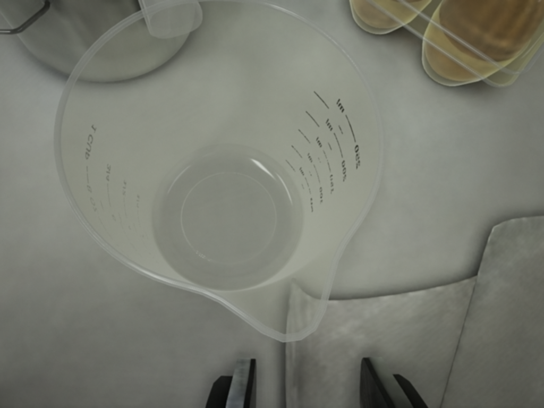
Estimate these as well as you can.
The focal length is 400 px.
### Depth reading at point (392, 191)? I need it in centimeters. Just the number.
19.2

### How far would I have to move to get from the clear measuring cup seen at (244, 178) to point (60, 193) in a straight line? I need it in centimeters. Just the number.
8.2

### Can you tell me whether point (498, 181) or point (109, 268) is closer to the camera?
point (109, 268)

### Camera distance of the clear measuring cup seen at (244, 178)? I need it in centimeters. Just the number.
18.5

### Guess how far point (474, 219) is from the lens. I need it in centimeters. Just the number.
19.1

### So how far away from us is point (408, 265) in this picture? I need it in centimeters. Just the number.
18.2

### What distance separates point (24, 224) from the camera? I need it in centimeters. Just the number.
17.1

